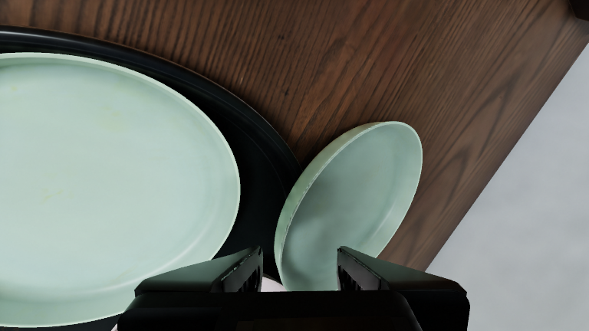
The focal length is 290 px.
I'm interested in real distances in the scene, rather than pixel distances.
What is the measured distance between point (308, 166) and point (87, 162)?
5.54 inches

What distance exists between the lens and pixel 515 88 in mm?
344

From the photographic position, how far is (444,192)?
392 millimetres

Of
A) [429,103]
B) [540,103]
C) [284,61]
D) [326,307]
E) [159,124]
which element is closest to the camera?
[326,307]

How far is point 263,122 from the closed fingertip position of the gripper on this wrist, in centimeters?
9.0

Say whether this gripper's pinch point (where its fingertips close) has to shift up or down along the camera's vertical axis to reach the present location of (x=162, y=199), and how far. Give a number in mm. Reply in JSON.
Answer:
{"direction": "up", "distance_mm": 25}

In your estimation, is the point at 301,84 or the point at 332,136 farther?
the point at 332,136

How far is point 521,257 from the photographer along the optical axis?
0.388 m

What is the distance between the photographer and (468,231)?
1.462 ft

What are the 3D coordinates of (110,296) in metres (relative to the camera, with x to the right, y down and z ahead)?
(-0.139, 0.100, 0.223)

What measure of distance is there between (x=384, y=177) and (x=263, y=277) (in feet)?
0.513

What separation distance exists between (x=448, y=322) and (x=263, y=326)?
0.051 m

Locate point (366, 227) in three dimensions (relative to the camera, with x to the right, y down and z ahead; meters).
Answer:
(0.082, 0.070, 0.332)

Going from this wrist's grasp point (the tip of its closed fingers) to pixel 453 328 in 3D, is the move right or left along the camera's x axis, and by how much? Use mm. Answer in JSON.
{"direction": "right", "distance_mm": 40}

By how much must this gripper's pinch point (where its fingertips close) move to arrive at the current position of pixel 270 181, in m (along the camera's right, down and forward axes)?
(-0.023, -0.035, 0.094)

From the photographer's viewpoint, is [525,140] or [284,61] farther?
[525,140]

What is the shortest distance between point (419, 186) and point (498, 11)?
0.192 m

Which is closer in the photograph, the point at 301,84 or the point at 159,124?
the point at 159,124

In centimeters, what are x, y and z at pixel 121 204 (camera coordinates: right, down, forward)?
(-11.6, 2.6, 19.8)

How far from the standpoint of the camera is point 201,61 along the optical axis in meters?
0.182

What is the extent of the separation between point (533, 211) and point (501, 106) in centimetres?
15.0

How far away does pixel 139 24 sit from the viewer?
0.160 metres

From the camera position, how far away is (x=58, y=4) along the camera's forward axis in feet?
0.466

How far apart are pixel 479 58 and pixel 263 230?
270 millimetres

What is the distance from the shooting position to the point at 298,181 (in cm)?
21.7

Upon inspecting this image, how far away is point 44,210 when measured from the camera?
17.8 cm

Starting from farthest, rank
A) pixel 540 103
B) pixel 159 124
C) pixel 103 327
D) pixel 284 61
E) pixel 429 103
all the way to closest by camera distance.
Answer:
pixel 540 103 > pixel 429 103 > pixel 103 327 > pixel 284 61 > pixel 159 124
